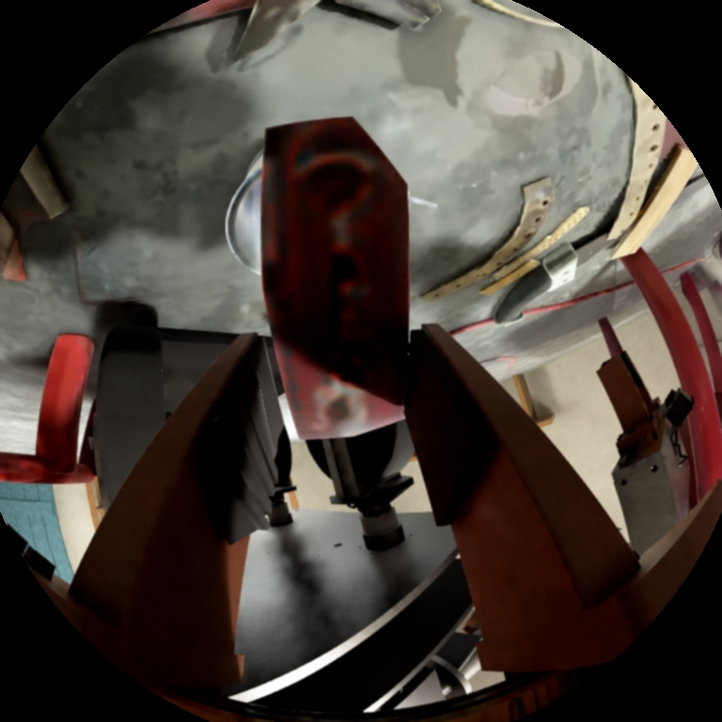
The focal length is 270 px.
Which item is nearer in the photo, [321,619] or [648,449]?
[648,449]

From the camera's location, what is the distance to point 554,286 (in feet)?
0.929

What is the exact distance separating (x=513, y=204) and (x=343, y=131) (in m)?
0.206

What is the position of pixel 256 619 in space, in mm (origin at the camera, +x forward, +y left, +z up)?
(141, 90, -221)

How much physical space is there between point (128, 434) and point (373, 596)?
0.732 feet

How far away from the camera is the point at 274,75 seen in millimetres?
62

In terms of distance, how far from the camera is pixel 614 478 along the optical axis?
0.385ft

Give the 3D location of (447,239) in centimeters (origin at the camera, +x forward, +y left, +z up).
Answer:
(20.4, -7.3, 10.3)

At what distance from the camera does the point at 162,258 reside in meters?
0.136

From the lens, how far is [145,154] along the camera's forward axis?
70mm

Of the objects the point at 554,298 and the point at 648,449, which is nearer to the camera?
the point at 648,449

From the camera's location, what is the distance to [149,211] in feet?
0.330

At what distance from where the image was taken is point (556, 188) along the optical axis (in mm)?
150

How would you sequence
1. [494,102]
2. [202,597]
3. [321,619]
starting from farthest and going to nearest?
[321,619] > [494,102] > [202,597]

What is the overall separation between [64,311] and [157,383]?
13.8 centimetres

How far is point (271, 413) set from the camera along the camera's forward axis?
6.0cm

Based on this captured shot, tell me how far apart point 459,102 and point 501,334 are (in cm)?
53.8

